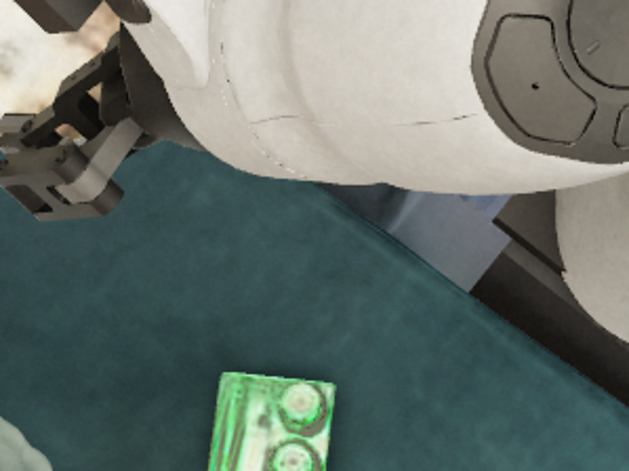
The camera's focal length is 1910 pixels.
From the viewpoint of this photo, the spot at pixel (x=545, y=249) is 1.085 m away.
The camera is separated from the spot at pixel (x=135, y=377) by 1.051 m.
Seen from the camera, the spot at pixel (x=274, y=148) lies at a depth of 0.549 m.
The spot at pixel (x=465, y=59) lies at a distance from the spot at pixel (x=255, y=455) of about 0.606 m.
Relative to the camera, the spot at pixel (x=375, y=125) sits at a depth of 0.485 m.
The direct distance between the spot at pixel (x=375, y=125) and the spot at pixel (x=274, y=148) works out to 0.069 m.
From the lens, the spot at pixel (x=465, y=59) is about 0.448 m away.
